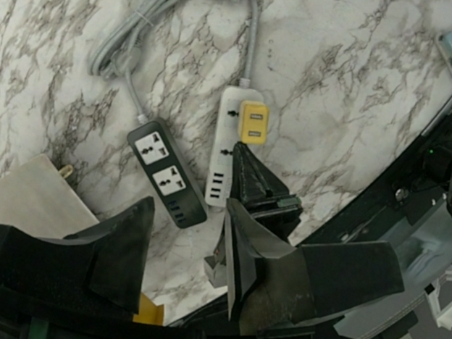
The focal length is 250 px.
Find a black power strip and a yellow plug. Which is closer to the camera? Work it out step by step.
Black power strip: at (185, 211), depth ≈ 34.4 cm
Yellow plug: at (254, 132), depth ≈ 25.0 cm
Compare the depths: 25.0 < 34.4
Closer: yellow plug
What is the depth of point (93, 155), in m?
0.34
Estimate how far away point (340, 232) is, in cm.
38.9
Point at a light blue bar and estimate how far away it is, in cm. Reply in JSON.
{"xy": [444, 45], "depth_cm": 21.6}
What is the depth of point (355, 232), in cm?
38.8
